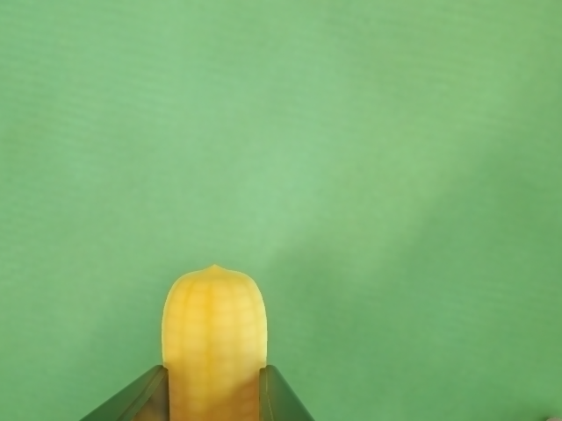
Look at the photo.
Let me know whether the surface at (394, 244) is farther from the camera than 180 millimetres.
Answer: no
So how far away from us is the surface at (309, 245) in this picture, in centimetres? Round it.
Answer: roughly 15 centimetres
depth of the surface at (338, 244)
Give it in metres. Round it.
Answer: roughly 0.15 metres
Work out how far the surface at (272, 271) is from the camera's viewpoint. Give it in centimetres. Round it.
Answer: roughly 15 centimetres
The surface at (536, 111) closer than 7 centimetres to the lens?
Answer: no
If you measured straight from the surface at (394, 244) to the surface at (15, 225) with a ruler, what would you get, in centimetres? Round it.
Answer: roughly 8 centimetres
